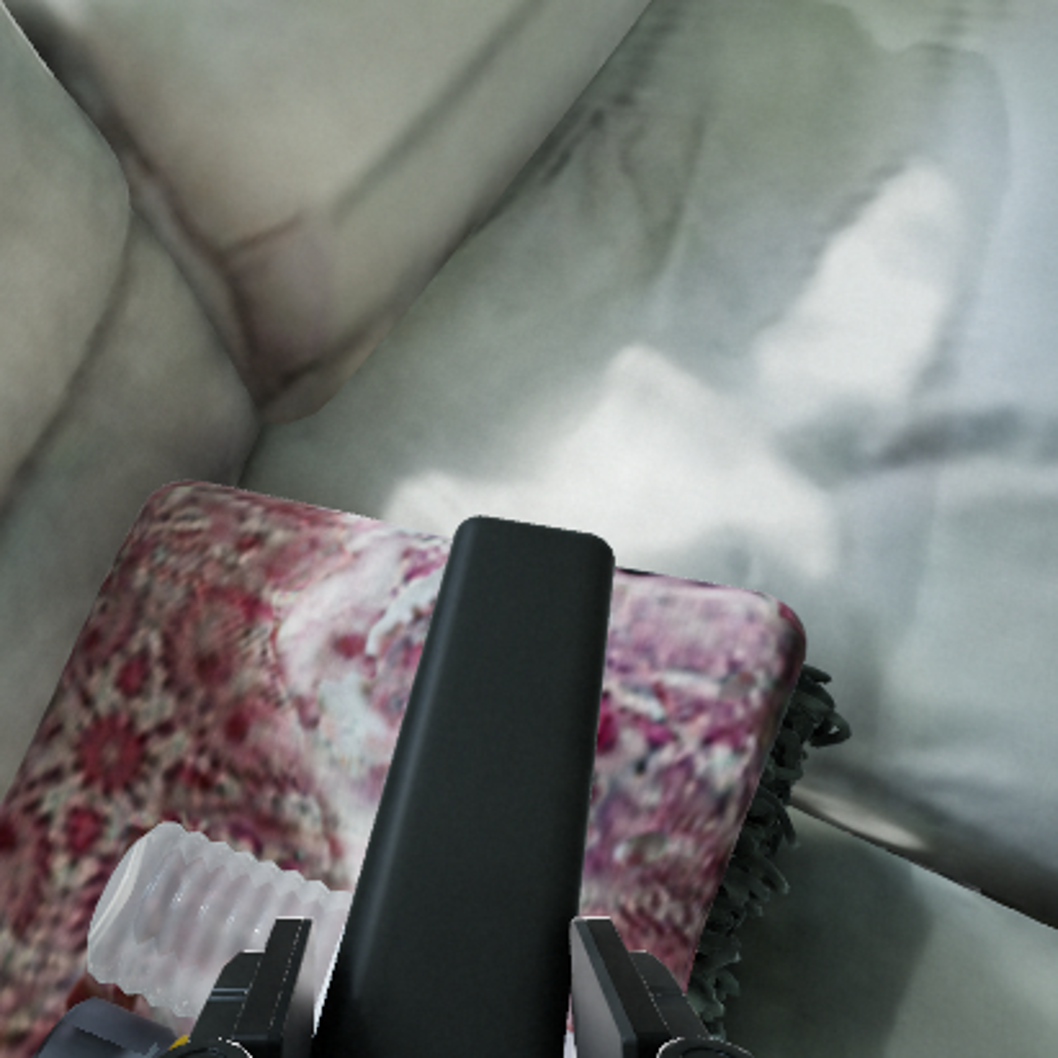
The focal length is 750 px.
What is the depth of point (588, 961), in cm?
11.2
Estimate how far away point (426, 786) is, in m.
0.142
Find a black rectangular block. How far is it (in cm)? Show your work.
Location: (487, 755)
Endpoints: (368, 836), (584, 860)
Size in pixels = √((584 - 368)² + (860 - 836)²) = 217 px
Real size ≈ 3.9 cm
Distance = focal length · real size / size in pixels = 750 · 3.9 / 217 = 13.5 cm
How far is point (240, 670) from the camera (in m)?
0.357
